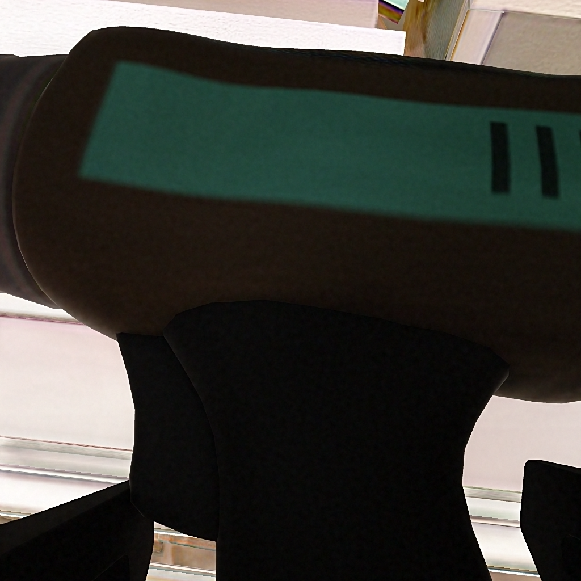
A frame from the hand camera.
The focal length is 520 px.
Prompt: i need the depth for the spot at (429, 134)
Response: Around 7.6 centimetres.

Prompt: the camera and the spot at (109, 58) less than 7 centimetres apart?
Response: No.

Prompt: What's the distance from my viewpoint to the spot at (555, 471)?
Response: Around 8.6 centimetres.

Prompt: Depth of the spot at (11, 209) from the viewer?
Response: Around 8.6 centimetres.

